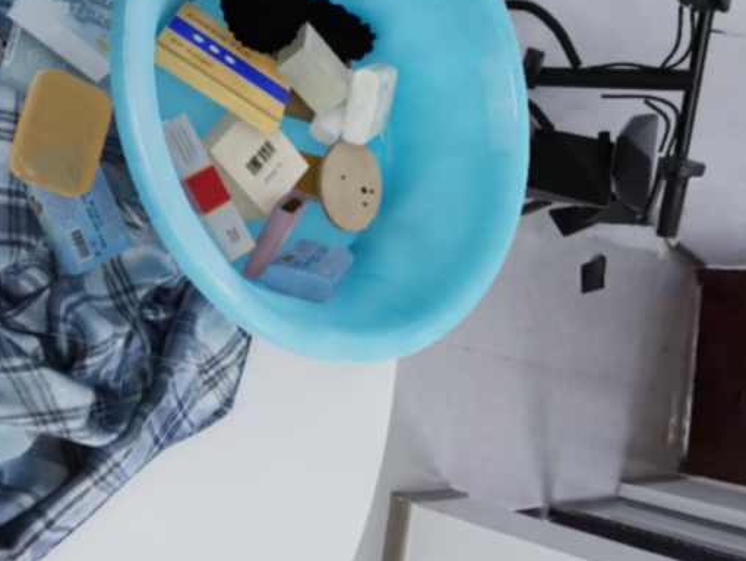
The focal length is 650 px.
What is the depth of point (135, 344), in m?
0.396
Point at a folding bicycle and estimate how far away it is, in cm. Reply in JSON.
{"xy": [622, 164], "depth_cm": 132.7}
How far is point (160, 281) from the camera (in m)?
0.442
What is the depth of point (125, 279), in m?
0.424
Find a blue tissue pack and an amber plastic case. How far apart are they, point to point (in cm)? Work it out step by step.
Blue tissue pack: pixel (331, 267), depth ~ 43.8 cm
Amber plastic case: pixel (54, 158), depth ~ 35.1 cm
Offset in the image plane ~ 16.1 cm
Depth offset = 43.8 - 35.1 = 8.7 cm
Straight-line distance = sqrt(offset in the image plane**2 + depth offset**2) = sqrt(16.1**2 + 8.7**2) = 18.3 cm
